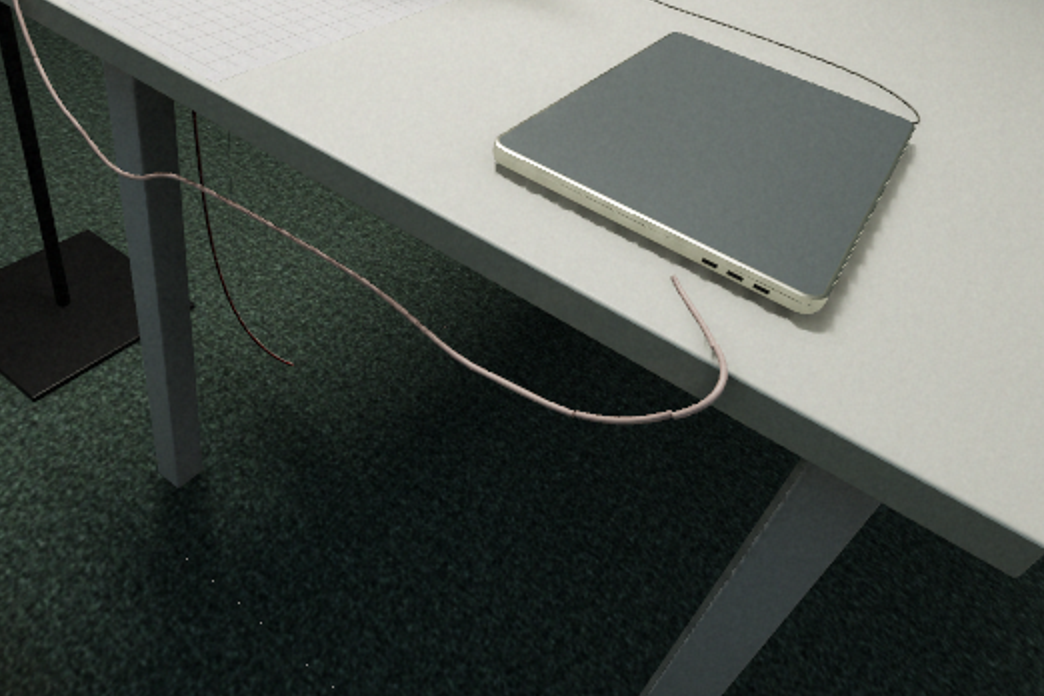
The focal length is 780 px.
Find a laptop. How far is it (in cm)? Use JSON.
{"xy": [767, 213], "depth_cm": 46.5}
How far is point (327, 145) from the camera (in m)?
0.475
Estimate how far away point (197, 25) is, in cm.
57.6
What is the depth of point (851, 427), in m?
0.358
